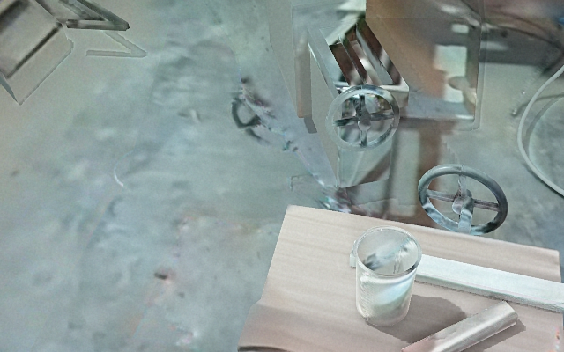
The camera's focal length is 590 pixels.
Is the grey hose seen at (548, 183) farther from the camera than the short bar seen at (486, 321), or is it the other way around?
The grey hose is further away.
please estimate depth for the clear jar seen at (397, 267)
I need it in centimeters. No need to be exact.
Its depth is about 107 centimetres.
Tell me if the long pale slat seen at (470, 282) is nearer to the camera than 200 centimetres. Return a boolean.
True
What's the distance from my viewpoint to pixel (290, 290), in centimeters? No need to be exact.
Somewhere near 113 centimetres.
